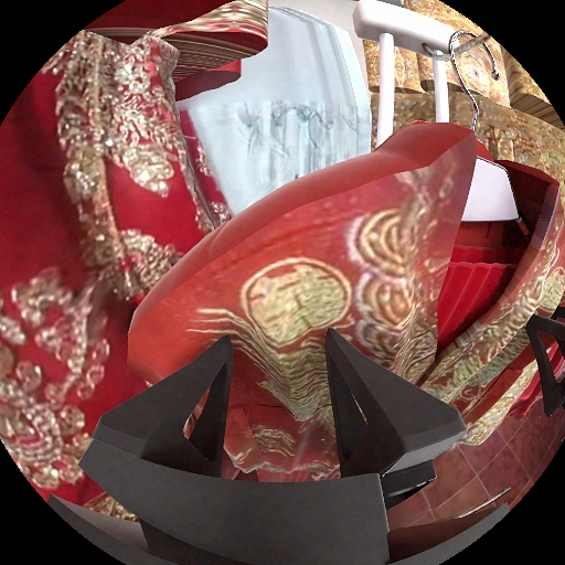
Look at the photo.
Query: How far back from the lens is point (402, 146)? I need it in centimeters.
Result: 7
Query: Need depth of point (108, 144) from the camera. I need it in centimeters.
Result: 9
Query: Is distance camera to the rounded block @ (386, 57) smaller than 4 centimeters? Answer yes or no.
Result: No
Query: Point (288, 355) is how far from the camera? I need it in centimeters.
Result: 10
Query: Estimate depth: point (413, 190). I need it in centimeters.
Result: 6
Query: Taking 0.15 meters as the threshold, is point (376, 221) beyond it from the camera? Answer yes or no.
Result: No
